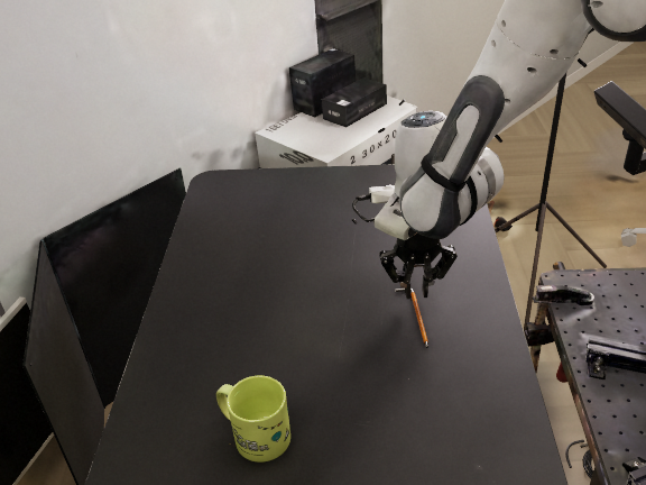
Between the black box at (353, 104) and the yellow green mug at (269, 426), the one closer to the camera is the yellow green mug.
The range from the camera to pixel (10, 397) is 1.69 meters.
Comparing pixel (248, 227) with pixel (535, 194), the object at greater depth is pixel (535, 194).
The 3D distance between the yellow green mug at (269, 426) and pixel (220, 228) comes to 0.63 meters.
